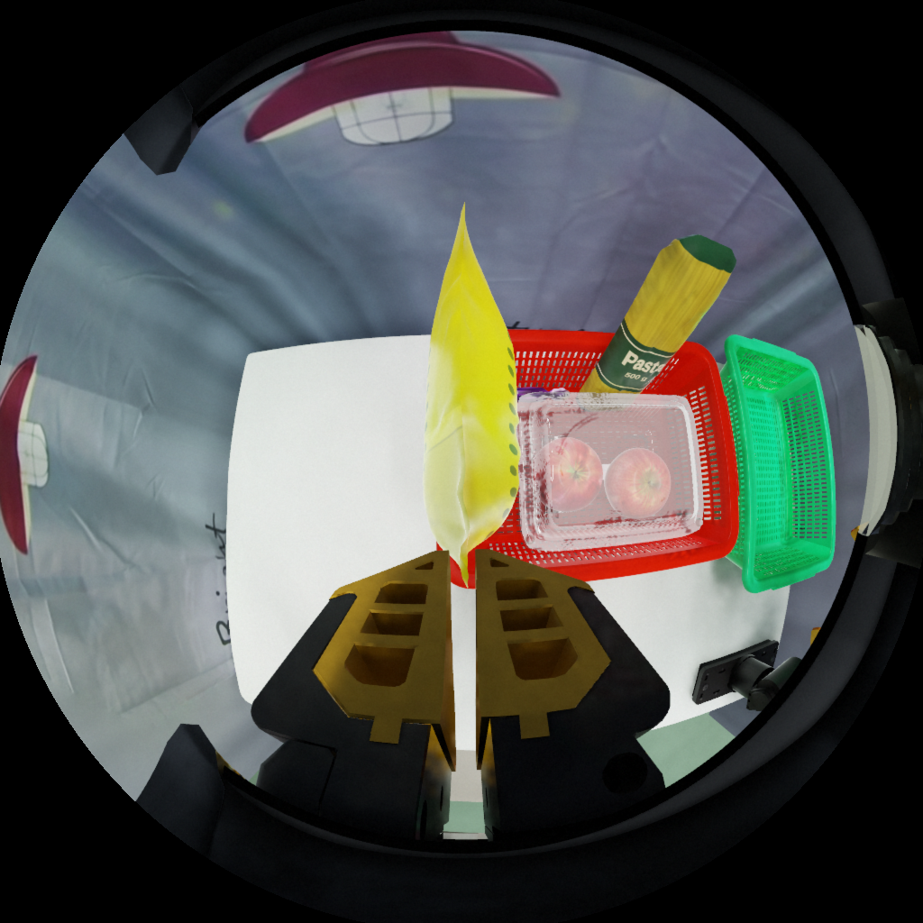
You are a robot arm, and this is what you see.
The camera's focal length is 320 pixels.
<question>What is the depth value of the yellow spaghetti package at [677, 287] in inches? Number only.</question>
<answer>8.1</answer>
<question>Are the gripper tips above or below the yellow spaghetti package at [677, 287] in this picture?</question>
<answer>below</answer>
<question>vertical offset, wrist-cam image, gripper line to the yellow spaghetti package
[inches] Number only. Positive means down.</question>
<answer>-3.9</answer>
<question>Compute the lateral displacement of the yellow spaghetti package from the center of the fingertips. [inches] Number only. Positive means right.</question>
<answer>7.2</answer>
